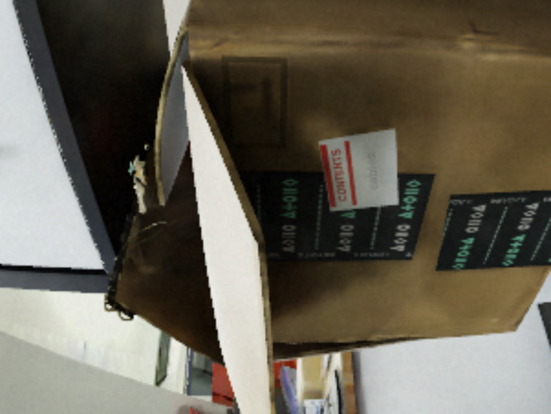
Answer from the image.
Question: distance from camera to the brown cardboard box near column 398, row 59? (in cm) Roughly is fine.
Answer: Its depth is about 23 cm.

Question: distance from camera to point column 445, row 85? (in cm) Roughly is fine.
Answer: Its depth is about 23 cm.

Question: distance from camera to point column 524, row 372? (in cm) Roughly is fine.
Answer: Its depth is about 169 cm.

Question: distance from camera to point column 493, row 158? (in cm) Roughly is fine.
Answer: Its depth is about 27 cm.

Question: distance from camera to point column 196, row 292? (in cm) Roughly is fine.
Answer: Its depth is about 41 cm.

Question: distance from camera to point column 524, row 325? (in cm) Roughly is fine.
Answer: Its depth is about 182 cm.

